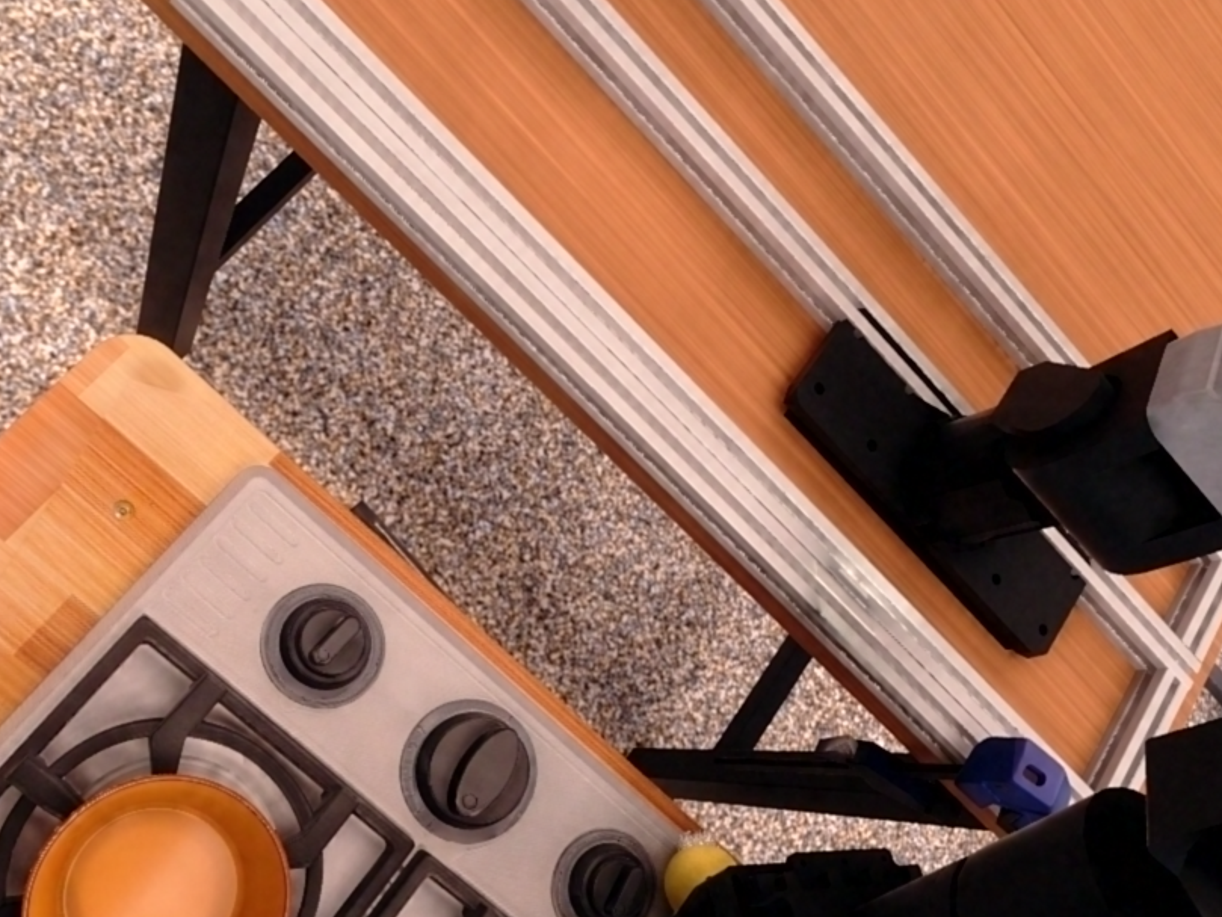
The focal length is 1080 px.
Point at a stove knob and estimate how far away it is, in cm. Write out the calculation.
Position in the image: (450, 771)
Edge pixels: (472, 711), (472, 829)
Apparent size = 829 - 711 = 118 px
Actual size ≈ 4.7 cm
Distance from the camera = focal length × actual size / apparent size = 1080 × 4.7 / 118 = 43.0 cm
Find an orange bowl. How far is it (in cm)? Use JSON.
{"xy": [144, 914], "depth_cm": 37.0}
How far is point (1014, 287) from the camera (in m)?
0.580
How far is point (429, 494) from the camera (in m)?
1.026
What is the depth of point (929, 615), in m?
0.561
